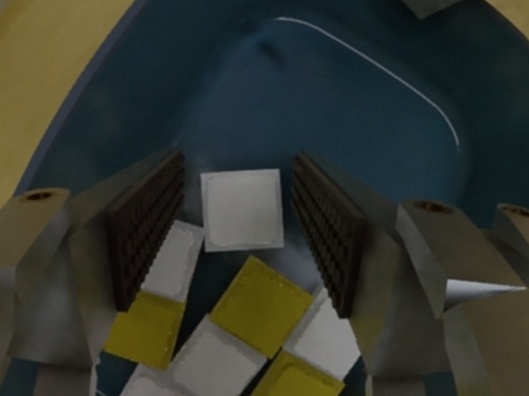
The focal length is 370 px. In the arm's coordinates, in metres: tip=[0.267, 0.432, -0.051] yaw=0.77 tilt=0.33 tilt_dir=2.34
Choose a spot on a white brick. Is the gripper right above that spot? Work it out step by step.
White brick: pixel (255, 198)
Where the gripper would land: (238, 181)
Gap right in the picture ≈ 0.006 m
Gap up in the picture ≈ -0.006 m
Picture right, in the arm's axes = (cos(yaw), sin(yaw)) = (cos(0.77), sin(0.77)) = (0.718, 0.696)
Picture up, in the arm's axes = (-sin(yaw), cos(yaw)) = (-0.696, 0.718)
Move = gap right * picture right + gap up * picture up = 0.006 * (0.718, 0.696) + (-0.006) * (-0.696, 0.718) = (0.008, 0.000) m
Goal = tip + move = (0.267, 0.432) + (0.008, 0.000) = (0.275, 0.432) m
Length of the move = sqrt(0.008^2 + 0.000^2) = 0.008 m
Lined up (within 0.02 m)? 0.008 < 0.02, so yes
